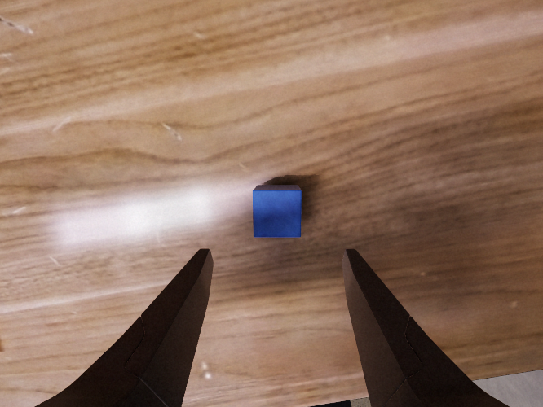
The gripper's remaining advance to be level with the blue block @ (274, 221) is 28 millimetres.
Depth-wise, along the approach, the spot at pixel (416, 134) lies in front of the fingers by 73 millimetres.
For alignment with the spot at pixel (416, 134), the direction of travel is right.
